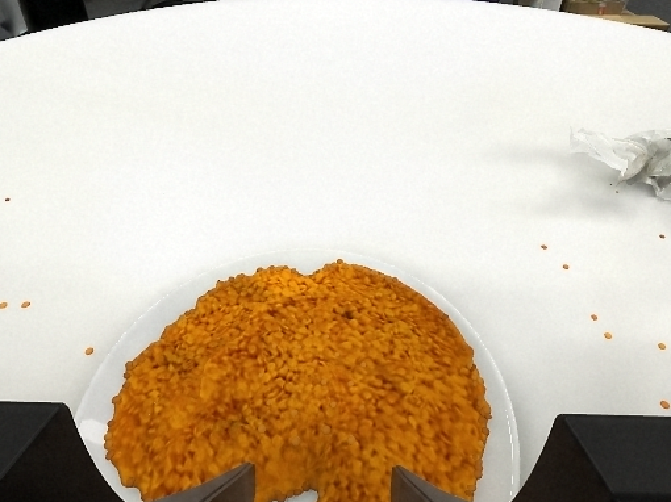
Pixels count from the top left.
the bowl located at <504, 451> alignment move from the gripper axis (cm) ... 7.2 to the right; 3.1 down
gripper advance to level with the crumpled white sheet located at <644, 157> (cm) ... 25.6
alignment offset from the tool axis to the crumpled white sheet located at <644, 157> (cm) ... 24.9 to the right; 3.5 up
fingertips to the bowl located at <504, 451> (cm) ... 8.7
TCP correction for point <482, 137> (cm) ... 13.8 to the right; 3.6 up
